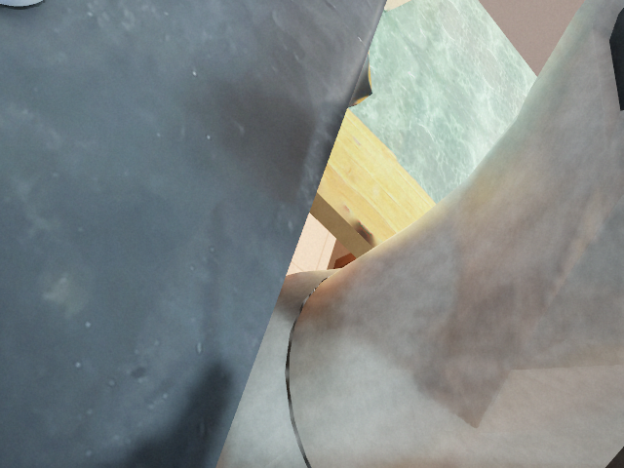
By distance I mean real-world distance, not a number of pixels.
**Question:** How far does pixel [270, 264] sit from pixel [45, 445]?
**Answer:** 0.153 m

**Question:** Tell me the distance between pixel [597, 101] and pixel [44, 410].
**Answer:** 0.248 m

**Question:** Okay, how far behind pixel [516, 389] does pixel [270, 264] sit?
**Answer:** 0.097 m

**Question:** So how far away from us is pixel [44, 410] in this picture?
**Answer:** 0.252 m

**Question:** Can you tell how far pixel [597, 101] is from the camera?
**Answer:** 0.258 m

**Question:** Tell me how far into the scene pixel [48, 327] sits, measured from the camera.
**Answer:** 0.266 m

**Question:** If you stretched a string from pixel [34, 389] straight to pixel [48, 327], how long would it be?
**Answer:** 0.026 m

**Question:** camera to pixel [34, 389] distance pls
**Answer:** 0.253 m

